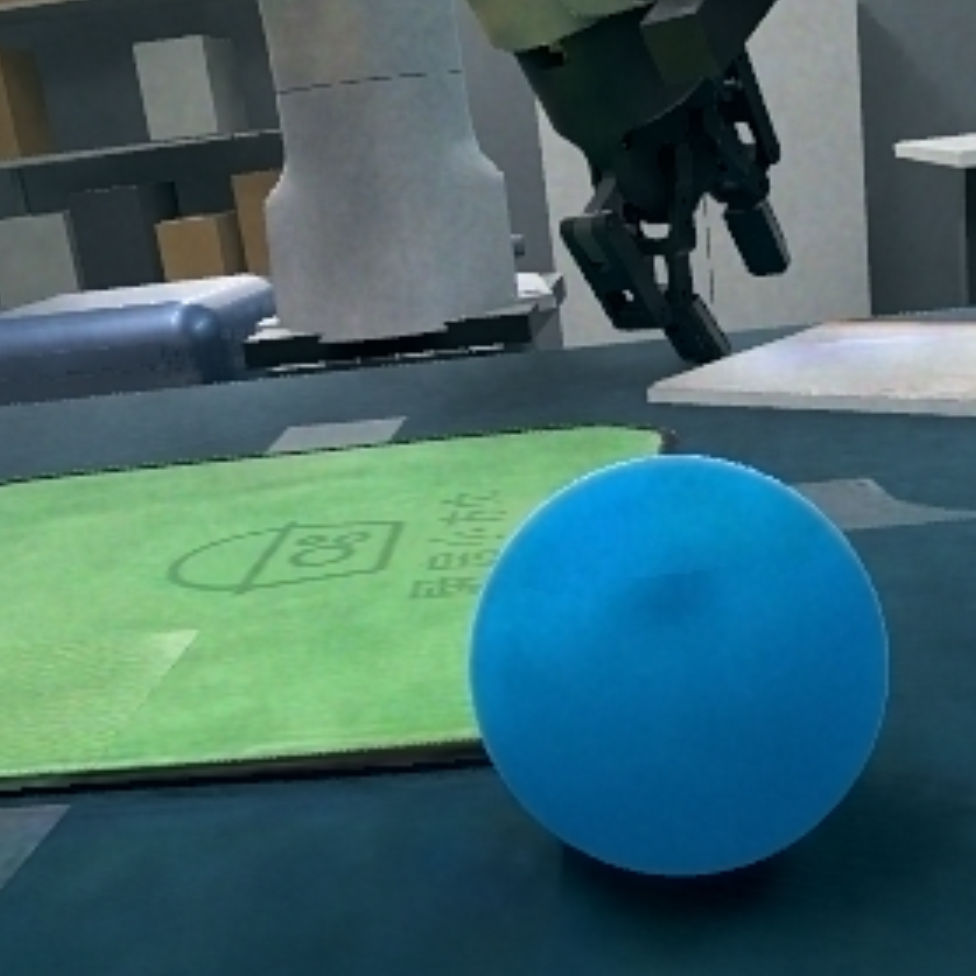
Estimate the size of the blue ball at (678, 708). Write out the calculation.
True size ≈ 6.0 cm
Edge pixels: (678, 454), (678, 873)
Apparent size = 873 - 454 = 419 px
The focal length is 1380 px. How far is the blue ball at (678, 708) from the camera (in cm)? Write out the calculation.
Distance from the camera = focal length * true size / apparent size = 1380 * 6.0 / 419 = 19.8 cm
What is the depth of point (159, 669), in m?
0.320
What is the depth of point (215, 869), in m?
0.232
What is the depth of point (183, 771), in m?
0.264
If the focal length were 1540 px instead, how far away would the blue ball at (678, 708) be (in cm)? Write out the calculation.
Distance from the camera = focal length * true size / apparent size = 1540 * 6.0 / 419 = 22.1 cm
